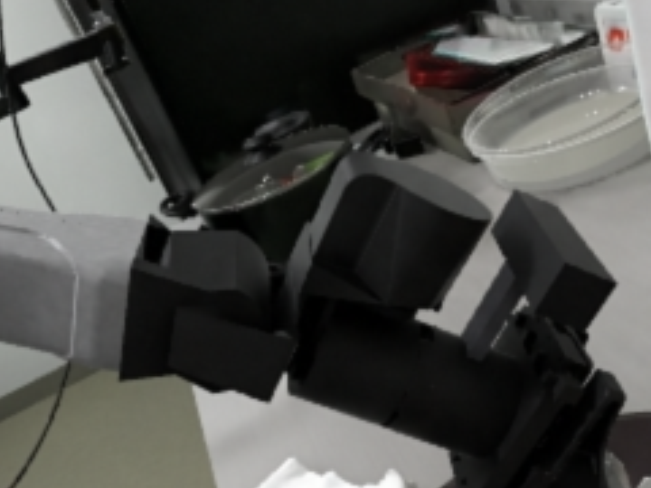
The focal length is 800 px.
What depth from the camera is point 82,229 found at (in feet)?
1.181

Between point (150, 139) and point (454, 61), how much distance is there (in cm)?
58.5

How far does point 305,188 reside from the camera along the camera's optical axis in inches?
41.93

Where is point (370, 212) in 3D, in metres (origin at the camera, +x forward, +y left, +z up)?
(0.347, -0.019, 0.012)

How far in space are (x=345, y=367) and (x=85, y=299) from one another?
0.392 ft

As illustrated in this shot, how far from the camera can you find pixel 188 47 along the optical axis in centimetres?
150.9

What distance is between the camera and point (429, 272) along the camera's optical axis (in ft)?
1.143

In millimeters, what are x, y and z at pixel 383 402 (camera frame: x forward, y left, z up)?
(371, -27, -75)

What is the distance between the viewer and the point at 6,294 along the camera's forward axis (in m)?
0.343

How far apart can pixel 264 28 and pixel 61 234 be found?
49.18 inches

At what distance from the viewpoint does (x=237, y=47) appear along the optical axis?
1.533 meters

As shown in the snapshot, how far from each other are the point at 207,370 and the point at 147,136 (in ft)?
4.082

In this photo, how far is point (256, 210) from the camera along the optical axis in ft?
3.495

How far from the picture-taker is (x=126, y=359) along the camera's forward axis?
1.145 feet

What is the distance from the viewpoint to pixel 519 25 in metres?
1.412

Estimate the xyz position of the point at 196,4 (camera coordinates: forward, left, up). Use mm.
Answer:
(1494, 233, 424)
